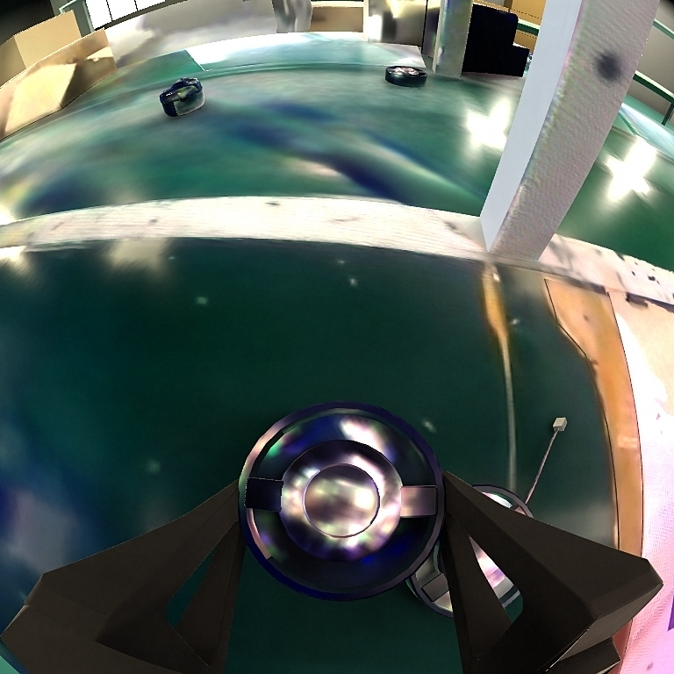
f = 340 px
[request] How do the short dark cylinder @ (x=186, y=96) and the point at (x=619, y=301) compare, which is closer to the camera?
[reply] the point at (x=619, y=301)
[request] How do the dark disc @ (x=324, y=511) and the point at (x=278, y=72) compare, which is closer to the camera?
[reply] the dark disc @ (x=324, y=511)
[request] How do the point at (x=226, y=636) and the point at (x=159, y=189) compare, which is closer to the camera?
[reply] the point at (x=226, y=636)
[request] How do the point at (x=238, y=145) and the point at (x=119, y=105) compare, which is closer to the camera?
[reply] the point at (x=238, y=145)
[request] From this vantage point, how far off is the point at (x=183, y=154)?
[reply] roughly 303 millimetres
[request] Can you measure the short dark cylinder @ (x=186, y=96) to the point at (x=619, y=301)?
[reply] roughly 543 millimetres
[request] Distance from the point at (x=238, y=145) to the dark disc @ (x=324, y=511)?
[reply] roughly 349 millimetres
